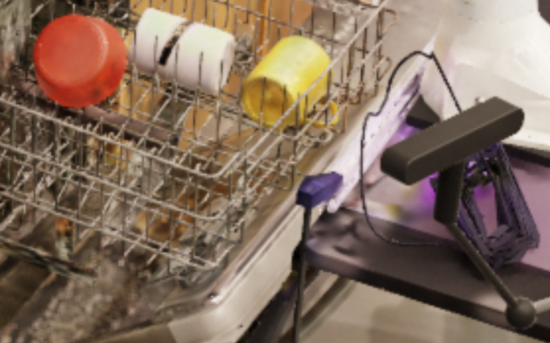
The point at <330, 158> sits 4.21 meters from the camera.
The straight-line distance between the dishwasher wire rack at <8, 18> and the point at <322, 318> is 0.56 meters.
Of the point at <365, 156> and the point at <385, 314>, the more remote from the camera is the point at <385, 314>.
